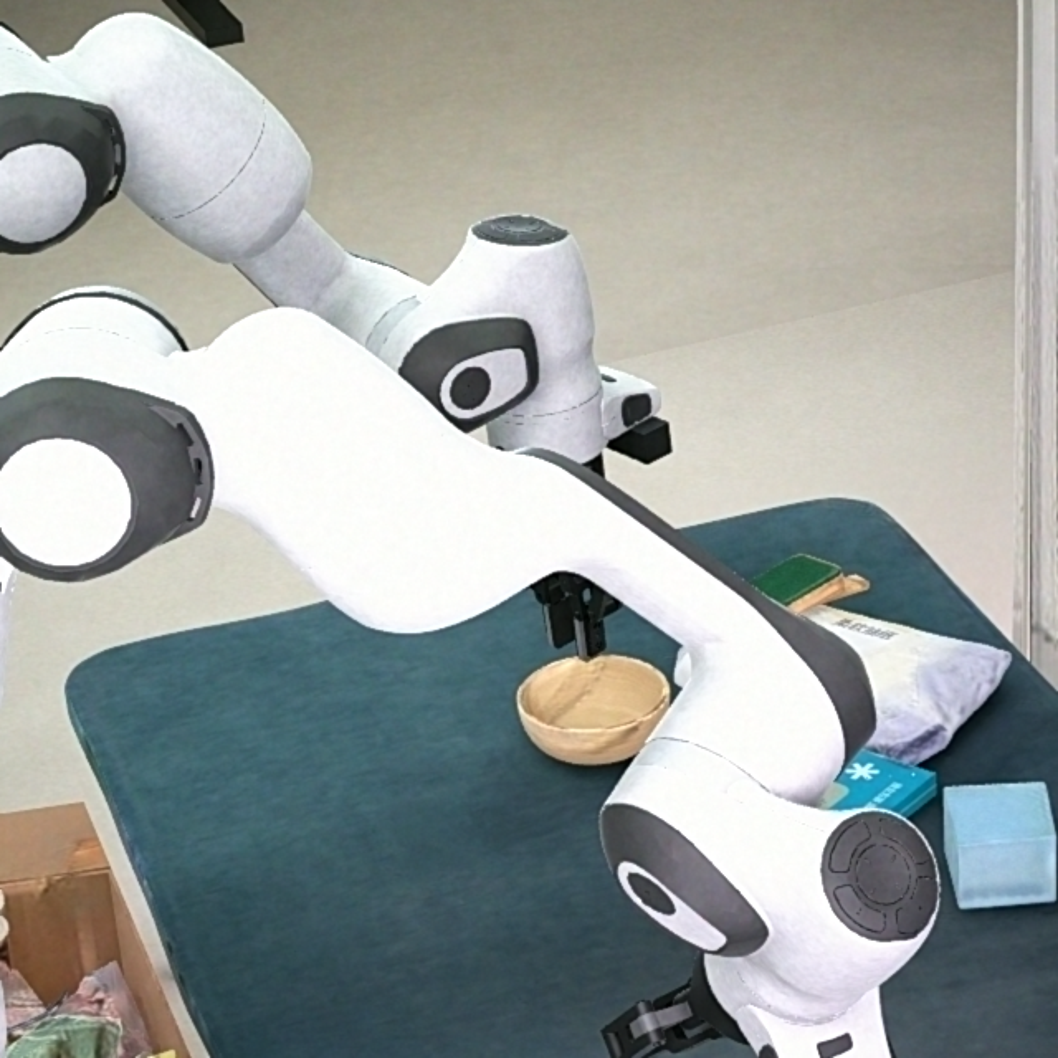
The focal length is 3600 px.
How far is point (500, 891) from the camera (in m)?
2.59
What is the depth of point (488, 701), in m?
2.83
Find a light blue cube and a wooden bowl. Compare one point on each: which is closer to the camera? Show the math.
Light blue cube: at (1017, 835), depth ≈ 250.2 cm
Wooden bowl: at (615, 714), depth ≈ 278.3 cm
Depths: 250.2 < 278.3
Answer: light blue cube
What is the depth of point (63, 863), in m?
3.28
